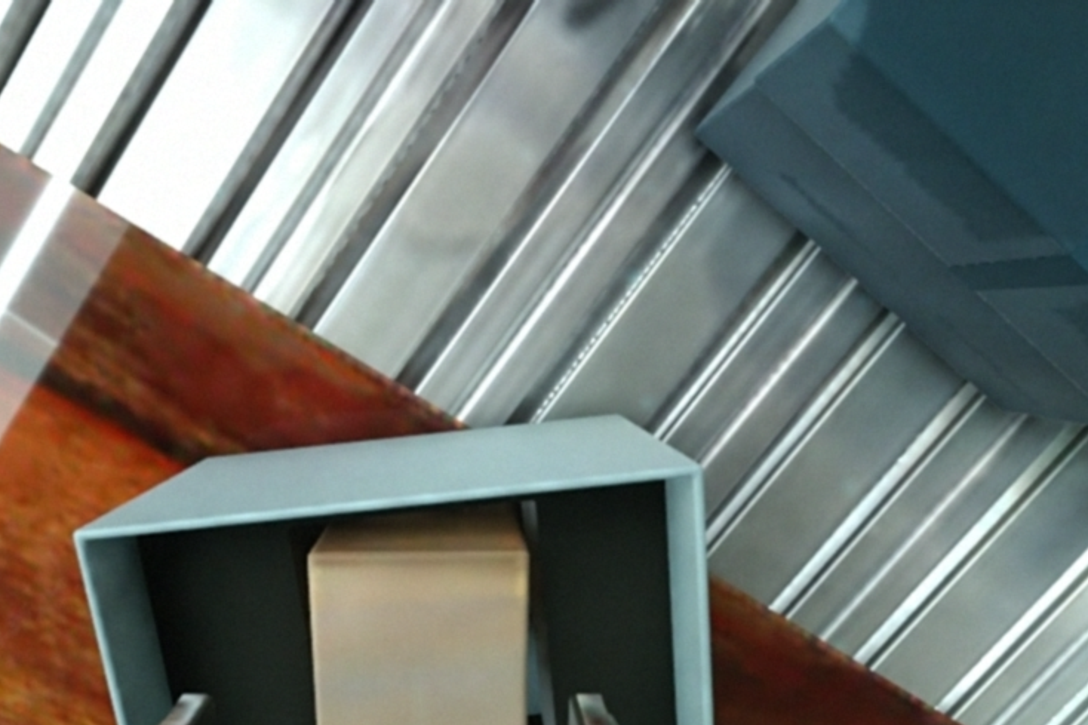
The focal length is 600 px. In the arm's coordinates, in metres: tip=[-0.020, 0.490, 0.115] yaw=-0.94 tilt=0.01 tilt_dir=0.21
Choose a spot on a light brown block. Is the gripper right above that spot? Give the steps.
Light brown block: at (409, 679)
Going straight down, the gripper lands at: (406, 656)
Gap right in the picture ≈ 0.000 m
Gap up in the picture ≈ -0.006 m
Picture right, in the arm's axes = (cos(yaw), sin(yaw)) = (cos(-0.94), sin(-0.94)) = (0.590, -0.808)
Picture up, in the arm's axes = (-sin(yaw), cos(yaw)) = (0.808, 0.590)
Move = gap right * picture right + gap up * picture up = 0.000 * (0.590, -0.808) + (-0.006) * (0.808, 0.590) = (-0.005, -0.004) m
Target = tip + move = (-0.020, 0.490) + (-0.005, -0.004) = (-0.025, 0.486) m
Distance to move = sqrt((-0.005)^2 + (-0.004)^2) = 0.006 m
Lined up (within 0.02 m)? 0.006 < 0.02, so yes
